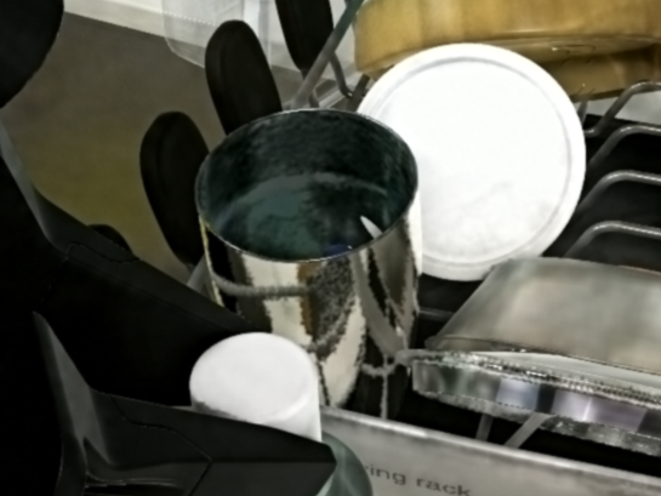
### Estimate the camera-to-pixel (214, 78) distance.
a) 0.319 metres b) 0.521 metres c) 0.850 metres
b

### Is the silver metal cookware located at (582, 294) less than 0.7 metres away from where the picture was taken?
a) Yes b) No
a

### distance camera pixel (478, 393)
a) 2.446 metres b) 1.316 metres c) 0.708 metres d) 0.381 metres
d

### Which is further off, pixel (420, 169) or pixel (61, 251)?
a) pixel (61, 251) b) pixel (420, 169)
b

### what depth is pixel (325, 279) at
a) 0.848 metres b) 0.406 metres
b

